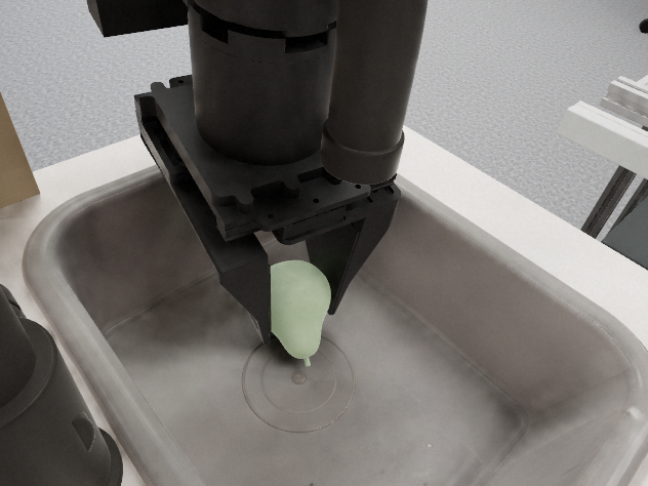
Check which of pixel (153, 205) and pixel (612, 363) is farther from the camera.
pixel (153, 205)
Check which of the green pear at (297, 309) and pixel (90, 33) is farther from the camera.
pixel (90, 33)
Check which of pixel (62, 413) and pixel (290, 317) is farther from the camera.
pixel (290, 317)
Quick check: how far is the green pear at (297, 309) from pixel (90, 33), in mm? Leave out the unit.
1921
Now find how far pixel (290, 317) is from pixel (153, 205). In mm, please. Leave out the unit.
93
